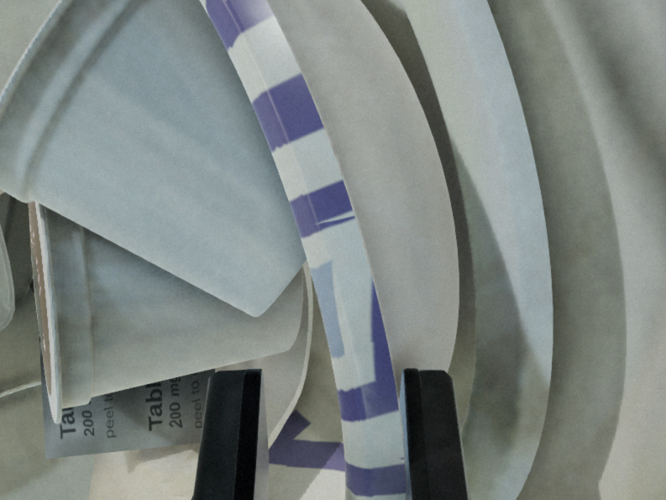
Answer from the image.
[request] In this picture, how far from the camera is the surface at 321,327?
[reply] 193 millimetres
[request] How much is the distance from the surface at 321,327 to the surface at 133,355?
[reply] 49 millimetres
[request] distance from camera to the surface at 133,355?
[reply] 155 millimetres
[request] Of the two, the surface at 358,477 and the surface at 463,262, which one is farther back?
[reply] the surface at 463,262
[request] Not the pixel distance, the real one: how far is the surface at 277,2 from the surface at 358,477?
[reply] 61 millimetres
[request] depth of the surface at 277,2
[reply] 118 millimetres
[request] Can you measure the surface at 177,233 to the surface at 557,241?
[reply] 53 millimetres
